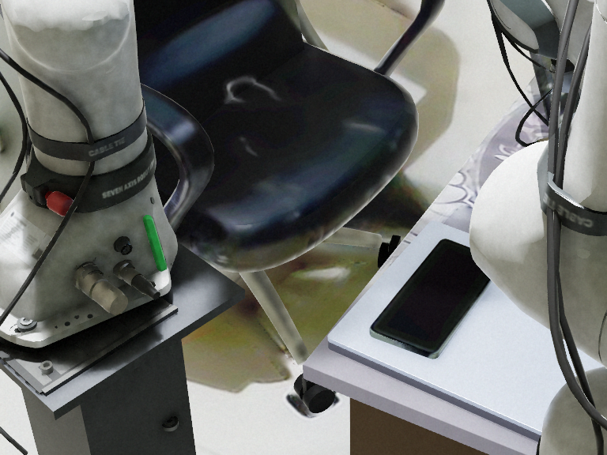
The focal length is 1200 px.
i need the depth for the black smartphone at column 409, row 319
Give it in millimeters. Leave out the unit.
1171
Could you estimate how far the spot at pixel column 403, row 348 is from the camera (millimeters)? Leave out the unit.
1150
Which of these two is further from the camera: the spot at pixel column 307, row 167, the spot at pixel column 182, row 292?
spot at pixel column 307, row 167
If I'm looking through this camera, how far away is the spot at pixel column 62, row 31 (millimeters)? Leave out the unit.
949
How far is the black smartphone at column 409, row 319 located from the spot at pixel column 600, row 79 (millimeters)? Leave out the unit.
610
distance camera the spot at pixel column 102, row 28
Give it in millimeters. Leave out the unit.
959
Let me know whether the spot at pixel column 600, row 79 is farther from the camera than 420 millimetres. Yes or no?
yes
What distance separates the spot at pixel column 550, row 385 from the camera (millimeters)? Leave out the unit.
1108
